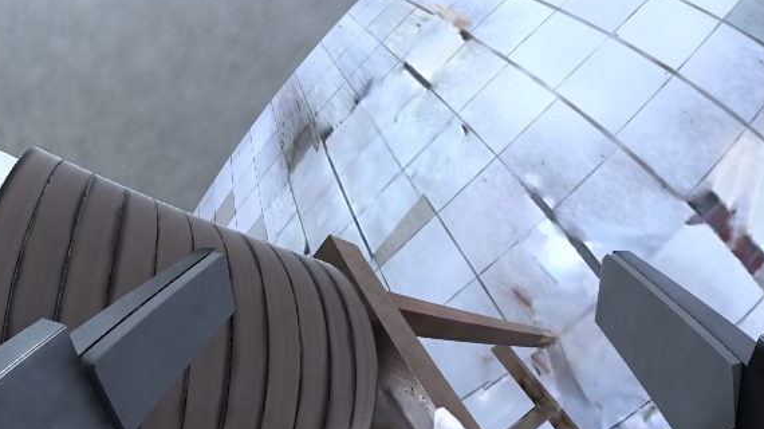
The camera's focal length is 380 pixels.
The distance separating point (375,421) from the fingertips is 28.7 cm.
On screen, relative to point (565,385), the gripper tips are higher.
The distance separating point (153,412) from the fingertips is 16.5 cm.
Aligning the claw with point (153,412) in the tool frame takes 12.9 cm to the left and 9.6 cm down.
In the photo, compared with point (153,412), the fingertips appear higher.
